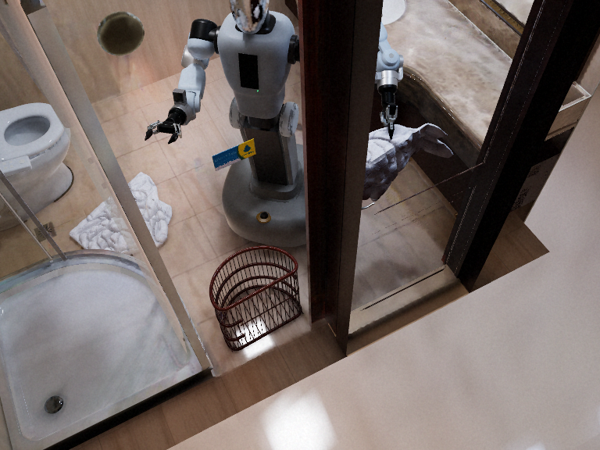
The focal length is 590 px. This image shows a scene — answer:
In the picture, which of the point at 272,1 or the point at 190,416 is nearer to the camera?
the point at 190,416

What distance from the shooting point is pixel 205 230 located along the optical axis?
316.7 centimetres

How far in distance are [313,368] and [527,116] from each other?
1447mm

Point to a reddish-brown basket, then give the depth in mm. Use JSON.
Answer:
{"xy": [223, 330], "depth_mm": 2676}

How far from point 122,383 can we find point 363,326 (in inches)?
45.31

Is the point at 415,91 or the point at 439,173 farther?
the point at 439,173

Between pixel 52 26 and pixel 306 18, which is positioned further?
pixel 306 18

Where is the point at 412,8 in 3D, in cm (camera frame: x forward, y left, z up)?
(290.2, -54.3, 105.3)

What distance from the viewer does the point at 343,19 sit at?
4.392 ft

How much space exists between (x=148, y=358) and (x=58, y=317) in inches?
20.25

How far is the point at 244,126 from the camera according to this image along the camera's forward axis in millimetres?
2464

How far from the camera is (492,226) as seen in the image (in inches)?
97.76

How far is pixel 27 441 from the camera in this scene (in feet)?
8.089

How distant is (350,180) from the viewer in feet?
5.607

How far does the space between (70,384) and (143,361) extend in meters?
0.341

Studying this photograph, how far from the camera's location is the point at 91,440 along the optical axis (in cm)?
259.3

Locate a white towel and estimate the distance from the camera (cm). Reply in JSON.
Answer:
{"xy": [377, 168], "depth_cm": 218.6}

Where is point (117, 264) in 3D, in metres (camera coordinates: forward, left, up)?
(2.913, 0.912, -0.198)

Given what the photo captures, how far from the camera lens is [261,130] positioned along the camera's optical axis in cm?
245.2
